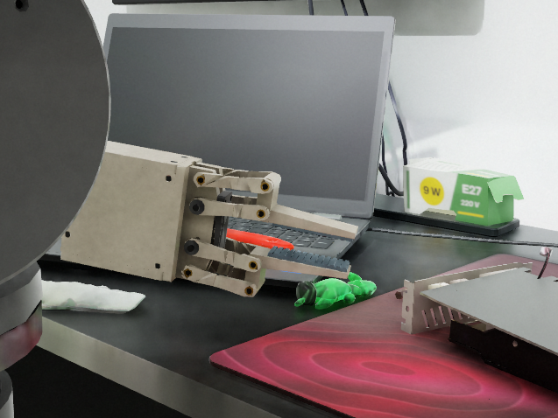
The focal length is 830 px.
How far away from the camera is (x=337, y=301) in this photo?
0.672 metres

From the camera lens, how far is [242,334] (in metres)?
0.591

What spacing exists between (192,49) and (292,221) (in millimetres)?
498

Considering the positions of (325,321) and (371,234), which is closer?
(325,321)

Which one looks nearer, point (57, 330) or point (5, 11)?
point (5, 11)

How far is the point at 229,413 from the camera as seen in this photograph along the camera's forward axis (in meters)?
0.490

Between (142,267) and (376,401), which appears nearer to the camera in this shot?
(376,401)

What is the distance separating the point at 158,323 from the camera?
2.001 ft

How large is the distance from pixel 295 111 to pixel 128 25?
249 millimetres

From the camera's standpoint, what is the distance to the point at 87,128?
0.250 metres

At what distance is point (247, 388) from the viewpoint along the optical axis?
0.499 metres

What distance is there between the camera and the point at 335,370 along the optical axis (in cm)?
52.1

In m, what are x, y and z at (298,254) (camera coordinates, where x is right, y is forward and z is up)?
(0.013, 0.560, -0.031)

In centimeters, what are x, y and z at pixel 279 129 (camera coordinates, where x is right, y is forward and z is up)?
(0.0, 93.9, 9.0)

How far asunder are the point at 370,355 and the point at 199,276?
0.415 feet

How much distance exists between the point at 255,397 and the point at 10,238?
0.277m

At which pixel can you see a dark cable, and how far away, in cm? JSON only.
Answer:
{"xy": [475, 239], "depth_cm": 83.7}

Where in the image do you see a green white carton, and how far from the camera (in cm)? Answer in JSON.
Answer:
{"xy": [487, 191], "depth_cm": 91.1}

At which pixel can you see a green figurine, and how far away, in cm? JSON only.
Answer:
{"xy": [316, 290], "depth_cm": 65.3}

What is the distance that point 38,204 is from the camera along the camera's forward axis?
24.2cm
